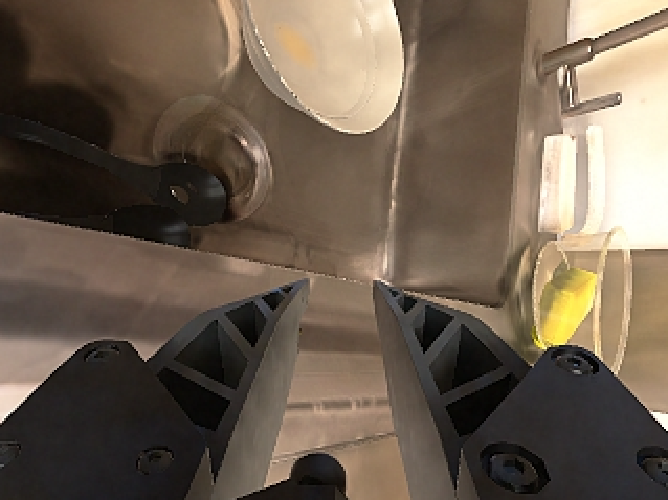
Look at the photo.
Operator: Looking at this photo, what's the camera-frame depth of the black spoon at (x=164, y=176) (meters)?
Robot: 0.320m
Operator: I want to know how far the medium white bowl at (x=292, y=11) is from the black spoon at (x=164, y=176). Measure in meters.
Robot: 0.198m
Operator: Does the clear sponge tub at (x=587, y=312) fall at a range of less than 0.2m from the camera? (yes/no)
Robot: no
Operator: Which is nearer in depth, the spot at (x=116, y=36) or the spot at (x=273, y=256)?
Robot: the spot at (x=116, y=36)
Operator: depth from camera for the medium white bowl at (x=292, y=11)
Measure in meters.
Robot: 0.387m
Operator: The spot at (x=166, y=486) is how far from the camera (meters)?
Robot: 0.038m
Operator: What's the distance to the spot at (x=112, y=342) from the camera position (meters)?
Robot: 0.060m
